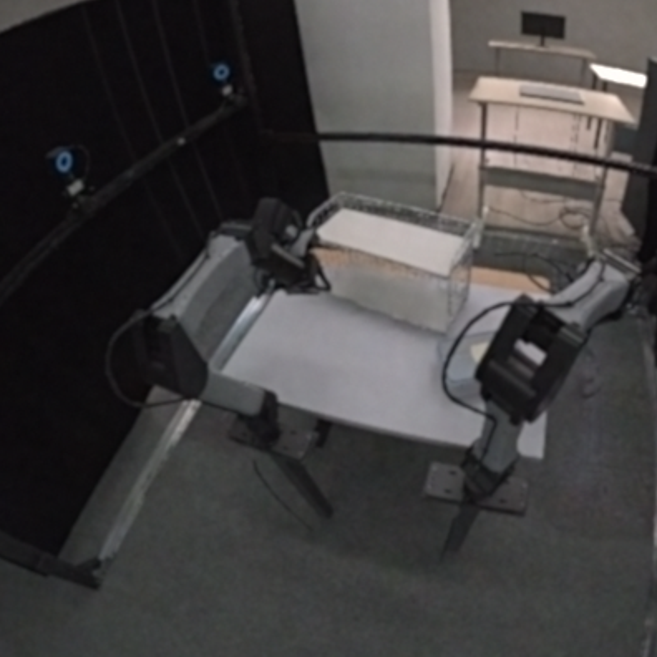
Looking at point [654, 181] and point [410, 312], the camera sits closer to point [410, 312].
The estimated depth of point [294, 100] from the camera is 1667 millimeters.
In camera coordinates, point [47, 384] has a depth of 1163 millimeters.
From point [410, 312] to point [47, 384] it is 1243 millimeters.
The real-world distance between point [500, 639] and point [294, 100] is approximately 2303 millimeters.
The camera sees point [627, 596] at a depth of 851 millimeters.
